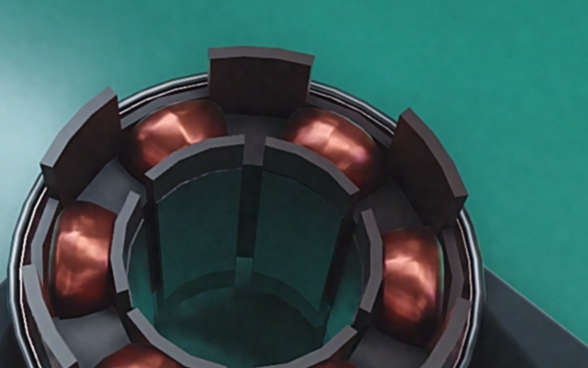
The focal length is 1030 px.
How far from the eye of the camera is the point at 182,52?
15.9cm

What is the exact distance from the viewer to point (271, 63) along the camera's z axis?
4.00 inches

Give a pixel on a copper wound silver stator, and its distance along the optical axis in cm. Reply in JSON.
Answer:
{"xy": [370, 195], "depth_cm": 10.6}

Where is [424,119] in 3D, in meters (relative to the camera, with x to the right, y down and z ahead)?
(0.019, -0.010, 0.156)

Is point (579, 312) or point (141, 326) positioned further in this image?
point (579, 312)

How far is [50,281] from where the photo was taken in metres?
0.09

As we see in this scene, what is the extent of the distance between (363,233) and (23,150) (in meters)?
0.07

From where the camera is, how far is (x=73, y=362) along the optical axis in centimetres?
8.4

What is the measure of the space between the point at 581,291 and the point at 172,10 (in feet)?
0.24

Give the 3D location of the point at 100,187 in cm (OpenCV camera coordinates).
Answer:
(-2.0, 0.0, 10.4)

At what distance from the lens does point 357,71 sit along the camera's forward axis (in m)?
0.16

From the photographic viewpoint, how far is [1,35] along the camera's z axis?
0.16 m

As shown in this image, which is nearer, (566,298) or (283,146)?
(283,146)

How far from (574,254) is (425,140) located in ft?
0.19

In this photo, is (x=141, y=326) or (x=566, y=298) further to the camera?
(x=566, y=298)

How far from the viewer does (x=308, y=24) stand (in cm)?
16.3

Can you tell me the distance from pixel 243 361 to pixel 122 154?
4.3 cm

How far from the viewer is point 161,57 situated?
15.8 cm
